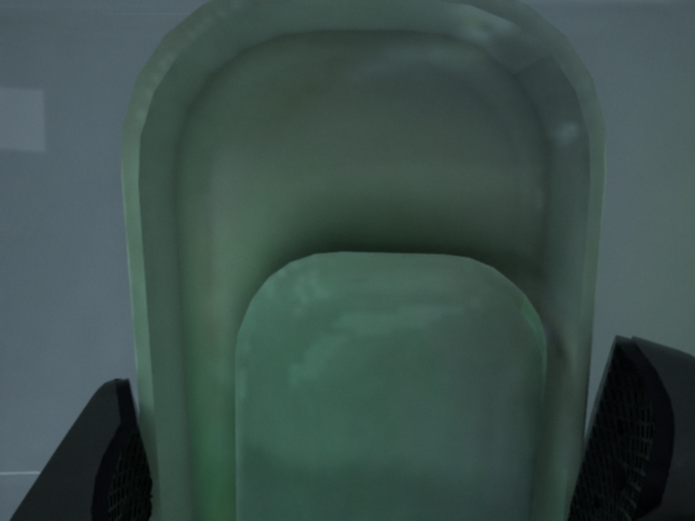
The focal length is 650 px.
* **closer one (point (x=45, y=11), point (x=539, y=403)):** point (x=539, y=403)
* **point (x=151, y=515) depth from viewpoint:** 118 millimetres
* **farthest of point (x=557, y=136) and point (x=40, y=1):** point (x=40, y=1)
